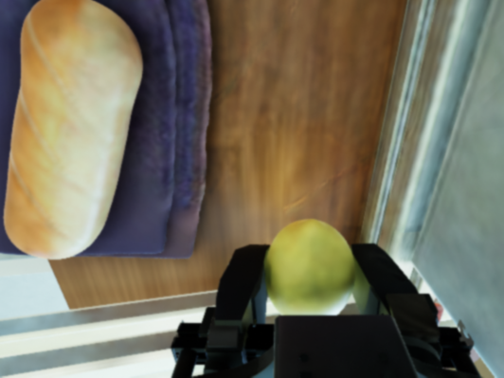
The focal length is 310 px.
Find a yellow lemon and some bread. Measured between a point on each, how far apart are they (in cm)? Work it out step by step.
Yellow lemon: at (300, 267), depth: about 11.7 cm
Bread: at (61, 45), depth: about 8.7 cm
Gap in the image plane: about 9.8 cm
Depth gap = 11.7 - 8.7 = 3.0 cm
Distance = sqrt(gap in the image plane^2 + depth gap^2) = sqrt(9.8^2 + 3.0^2) = 10.2 cm
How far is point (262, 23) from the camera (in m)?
0.127
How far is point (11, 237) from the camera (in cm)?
11.2
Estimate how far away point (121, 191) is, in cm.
13.7
